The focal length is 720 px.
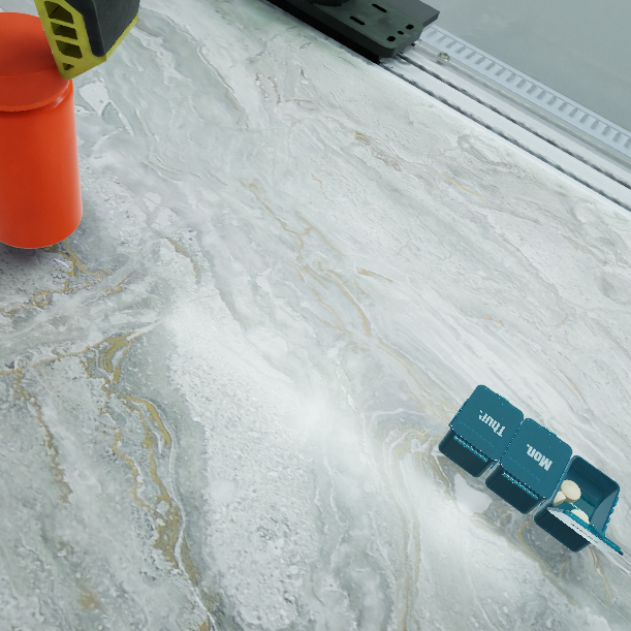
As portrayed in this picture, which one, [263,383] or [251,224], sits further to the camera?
[251,224]

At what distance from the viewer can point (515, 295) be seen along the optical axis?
47.8 centimetres

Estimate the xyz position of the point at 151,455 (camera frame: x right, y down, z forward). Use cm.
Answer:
(-7.8, 6.6, 34.3)

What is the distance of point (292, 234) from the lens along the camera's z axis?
0.46 meters

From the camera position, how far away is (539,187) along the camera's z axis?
56.3cm

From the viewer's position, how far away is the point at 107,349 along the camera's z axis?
372 millimetres

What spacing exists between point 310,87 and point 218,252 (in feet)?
0.68

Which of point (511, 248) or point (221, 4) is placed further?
point (221, 4)

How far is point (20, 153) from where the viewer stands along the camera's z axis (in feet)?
1.05

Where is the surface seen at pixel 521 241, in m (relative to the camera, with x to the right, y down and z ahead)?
(0.146, -0.054, 0.516)

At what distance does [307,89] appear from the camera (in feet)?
1.86

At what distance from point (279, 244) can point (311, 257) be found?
0.87 inches

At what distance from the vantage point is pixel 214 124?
1.673 feet

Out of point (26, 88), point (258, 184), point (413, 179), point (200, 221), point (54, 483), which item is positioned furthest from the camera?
point (413, 179)

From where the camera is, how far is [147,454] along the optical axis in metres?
0.34

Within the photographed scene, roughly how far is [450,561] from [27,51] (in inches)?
11.93

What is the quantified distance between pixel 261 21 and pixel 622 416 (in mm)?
431
